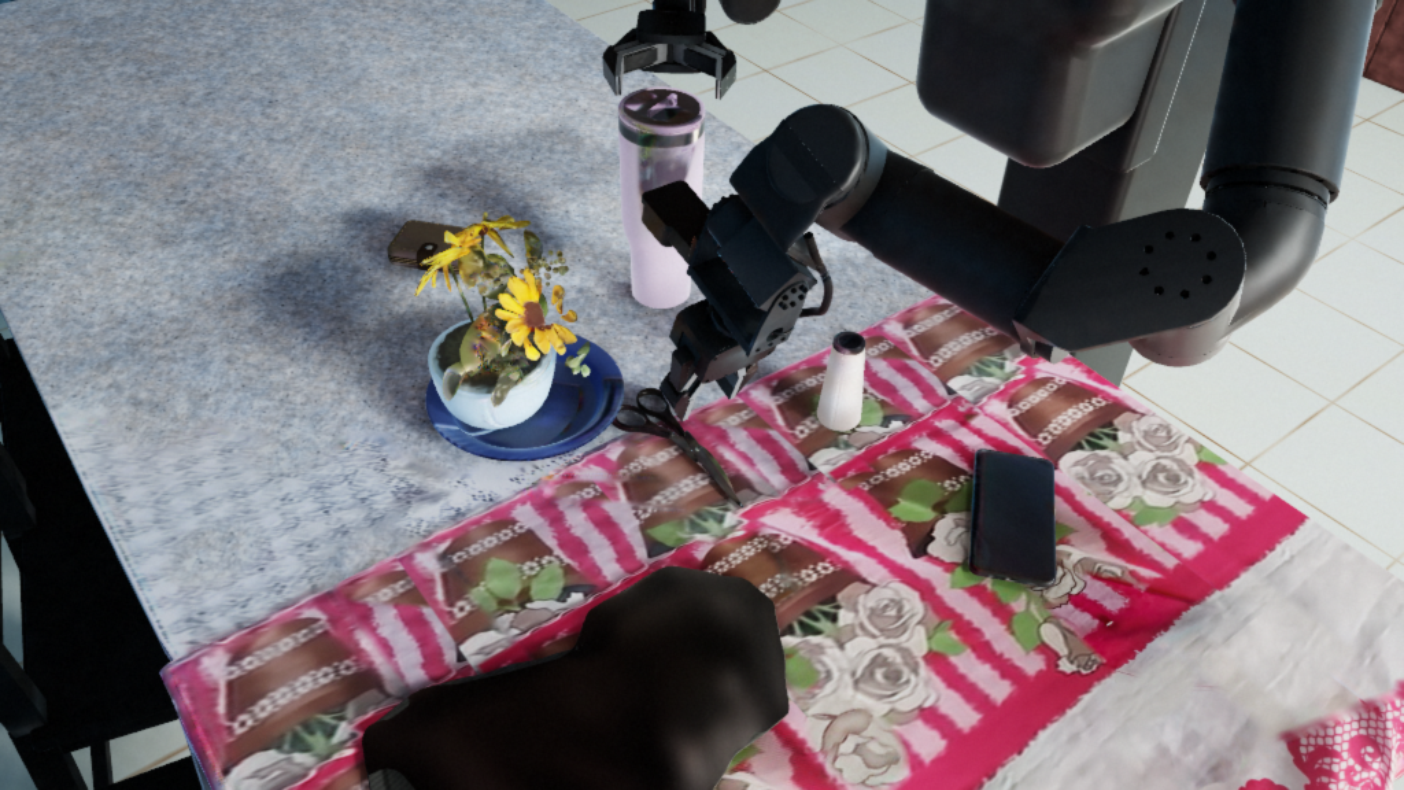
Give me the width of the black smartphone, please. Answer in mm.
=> 79
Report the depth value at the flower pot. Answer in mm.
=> 1115
